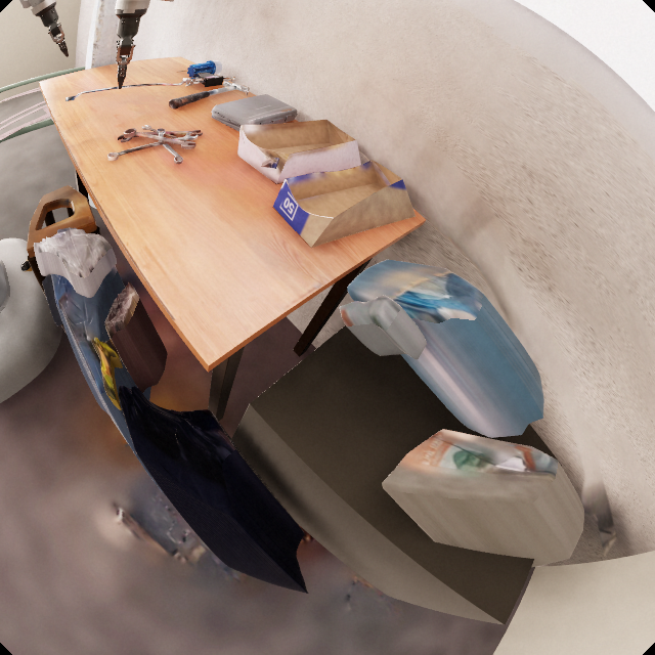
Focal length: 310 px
What's the as-the-crow-flies distance from the blue sack located at (466,350) to the spot at (296,428)? Measure in cm.
~32.0 centimeters
Find the depth of the spot at (211,361). Measure in cm.
~33.0 centimeters
Estimate depth: the blue sack located at (466,350). Measure in cm.
~48.3 centimeters
Estimate depth: the blue cardboard box located at (316,209). Measure in cm.
~54.4 centimeters
How far back from the lens is the black bag located at (217,485)? Measure in cm.
~52.1 centimeters
Depth estimate for the spot at (205,482), please. Measure in cm.
~51.6 centimeters
Tell me how far into the scene the spot at (296,428) sits, measured from the camera. Measure in cm.
~53.1 centimeters
Has the spot at (443,406) got more than 100 centimeters of space between it and the camera? (Y/N)
N
